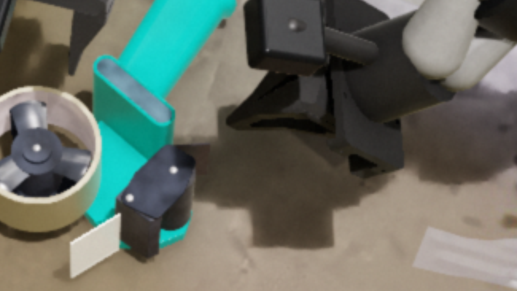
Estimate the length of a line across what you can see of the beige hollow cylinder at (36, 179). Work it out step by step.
Real size ≈ 9.6 cm
Edge pixels: (36, 86), (36, 232)
Apparent size = 232 - 86 = 146 px
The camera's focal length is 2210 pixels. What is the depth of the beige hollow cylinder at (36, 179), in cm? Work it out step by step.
Depth = focal length · real size / apparent size = 2210 · 9.6 / 146 = 145.3 cm
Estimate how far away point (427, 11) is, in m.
1.257
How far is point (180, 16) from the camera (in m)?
1.500
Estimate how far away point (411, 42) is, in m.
1.265
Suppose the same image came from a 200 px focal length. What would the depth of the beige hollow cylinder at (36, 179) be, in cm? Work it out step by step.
Depth = focal length · real size / apparent size = 200 · 9.6 / 146 = 13.2 cm
